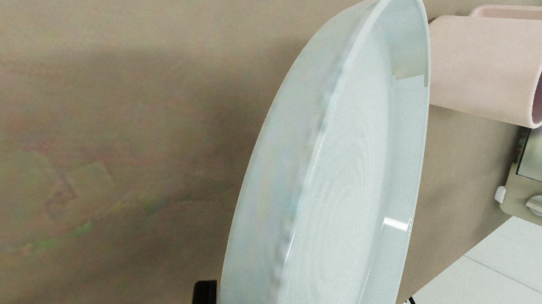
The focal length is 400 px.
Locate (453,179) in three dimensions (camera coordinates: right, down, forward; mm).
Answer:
(225, 33, 524)

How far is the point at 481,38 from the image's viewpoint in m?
0.320

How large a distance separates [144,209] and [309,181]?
156 millimetres

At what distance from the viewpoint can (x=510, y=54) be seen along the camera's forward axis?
0.304 metres

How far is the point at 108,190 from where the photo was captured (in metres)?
0.194

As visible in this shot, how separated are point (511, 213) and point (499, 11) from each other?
1.306 feet

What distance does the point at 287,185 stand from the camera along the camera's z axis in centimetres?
8.3

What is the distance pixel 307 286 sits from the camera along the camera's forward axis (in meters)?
0.143

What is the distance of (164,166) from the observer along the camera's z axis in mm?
214

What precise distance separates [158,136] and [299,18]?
0.384 feet

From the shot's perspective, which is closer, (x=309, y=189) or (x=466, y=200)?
(x=309, y=189)

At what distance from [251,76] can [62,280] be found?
0.152m

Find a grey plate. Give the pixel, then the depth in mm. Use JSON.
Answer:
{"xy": [332, 169], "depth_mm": 146}

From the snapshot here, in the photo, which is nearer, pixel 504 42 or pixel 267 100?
pixel 267 100

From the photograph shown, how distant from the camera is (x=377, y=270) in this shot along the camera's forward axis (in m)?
0.238

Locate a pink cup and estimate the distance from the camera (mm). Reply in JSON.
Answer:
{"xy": [506, 77], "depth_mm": 305}

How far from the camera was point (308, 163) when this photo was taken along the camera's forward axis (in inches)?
3.20

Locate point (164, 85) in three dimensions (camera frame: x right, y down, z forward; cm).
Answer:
(-5.5, -3.4, 19.8)

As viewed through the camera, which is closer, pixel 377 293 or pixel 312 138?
pixel 312 138
